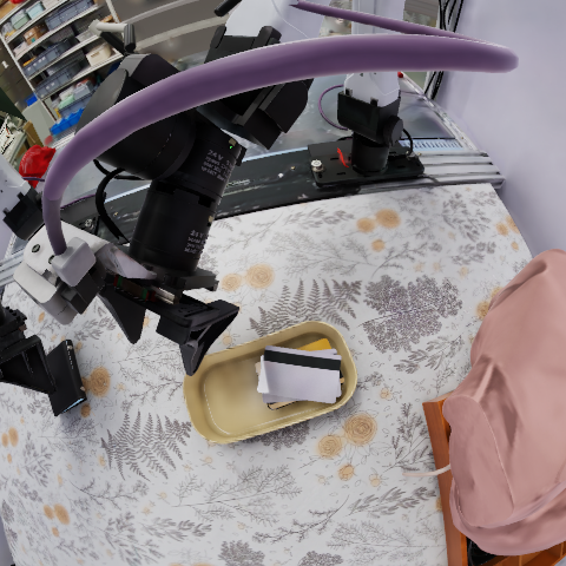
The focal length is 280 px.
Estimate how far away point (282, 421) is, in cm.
30.1
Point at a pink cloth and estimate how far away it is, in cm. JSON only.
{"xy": [540, 364], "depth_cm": 11.8}
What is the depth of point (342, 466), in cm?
27.4
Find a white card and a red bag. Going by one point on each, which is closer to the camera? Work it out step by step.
White card: at (317, 386), depth ~ 28.7 cm
Red bag: at (35, 156), depth ~ 59.7 cm
Compare the depths: 28.7 < 59.7
Answer: white card
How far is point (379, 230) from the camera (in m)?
0.400
